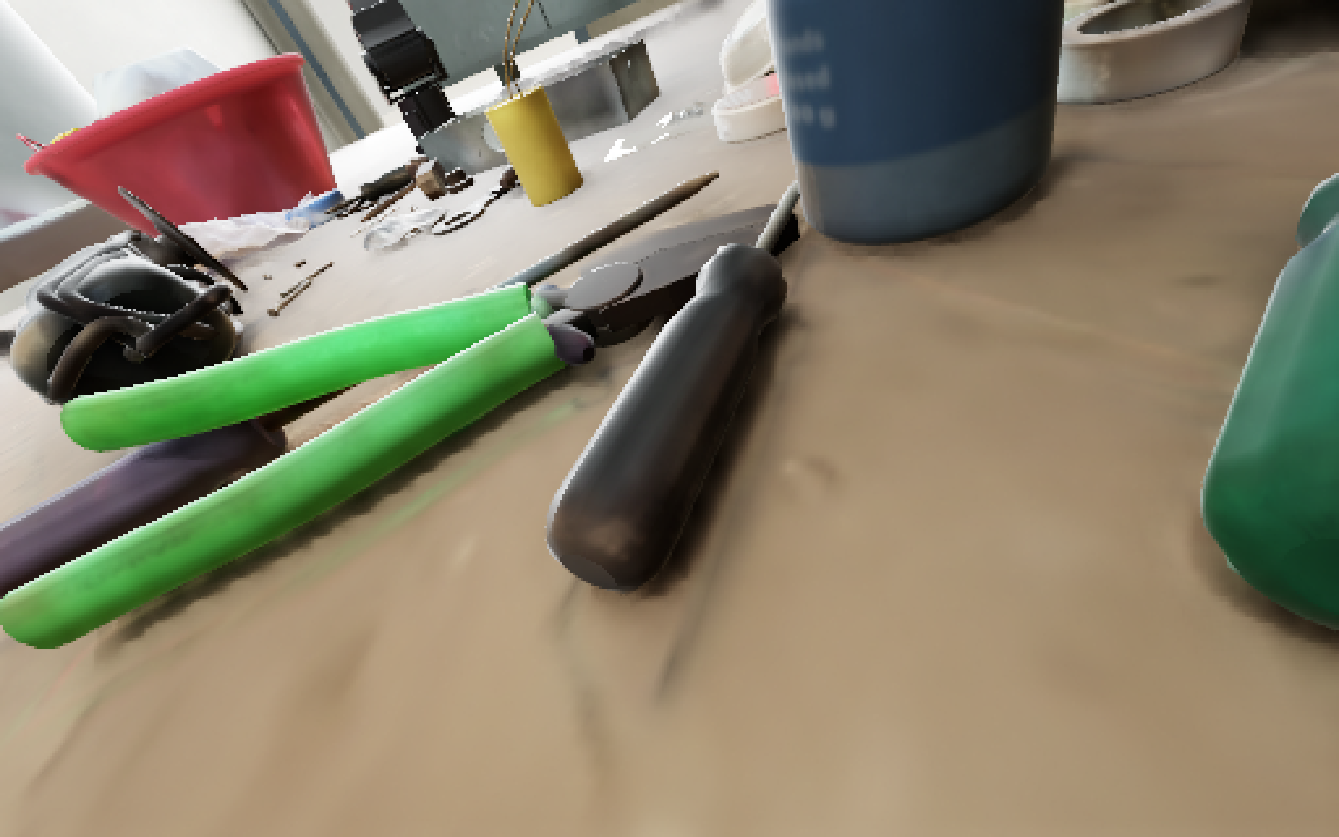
- Set the gripper width for the black handled screwdriver at pixel (738, 289): how wide is it (millimetres)?
- Best guess: 21 mm.
- Distance of the yellow capacitor from the lens (millimetres)?
- The yellow capacitor sits about 300 mm away.
- How far off is the yellow capacitor at pixel (532, 145) from the black handled screwdriver at pixel (738, 289) (millimetres)?
- Estimated: 235 mm.
